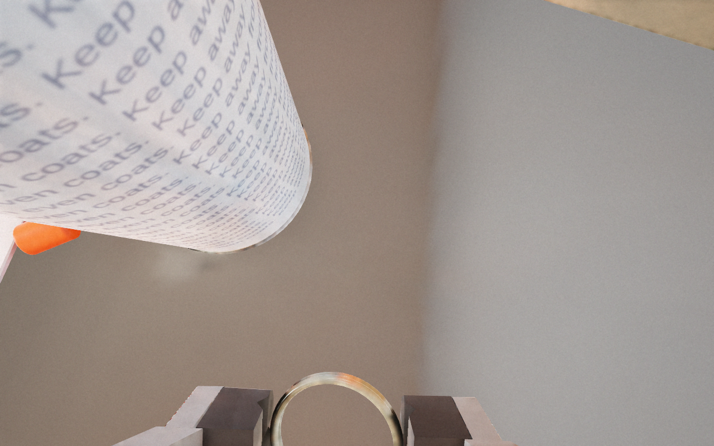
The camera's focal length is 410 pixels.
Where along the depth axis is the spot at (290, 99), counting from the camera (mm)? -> 84 millimeters
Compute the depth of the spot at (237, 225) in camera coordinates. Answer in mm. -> 86 millimeters
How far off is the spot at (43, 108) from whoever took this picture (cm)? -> 2.9 centimeters
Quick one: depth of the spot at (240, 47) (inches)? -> 1.9 inches
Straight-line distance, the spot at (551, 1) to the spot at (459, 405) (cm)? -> 11.9 centimeters
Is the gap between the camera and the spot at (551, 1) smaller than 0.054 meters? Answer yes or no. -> No
